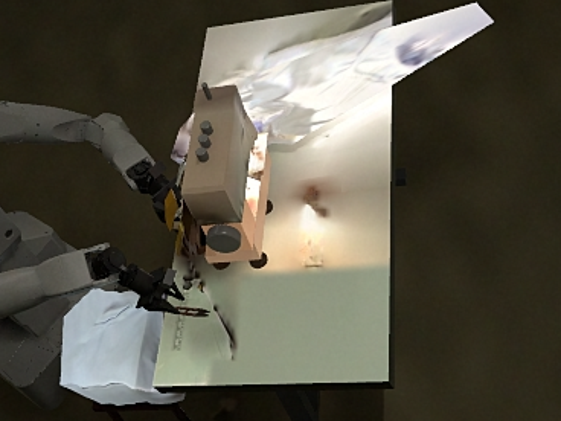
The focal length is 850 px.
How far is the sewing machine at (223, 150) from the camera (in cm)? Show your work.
True size ≈ 44.6 cm
Opposite edges: (213, 265), (229, 85)
Size in pixels = √((229 - 213)² + (265 - 85)²) = 181 px
Distance = focal length · true size / size in pixels = 850 · 44.6 / 181 = 209.4 cm
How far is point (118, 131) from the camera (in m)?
2.466
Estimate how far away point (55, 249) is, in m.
2.956
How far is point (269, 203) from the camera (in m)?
2.242
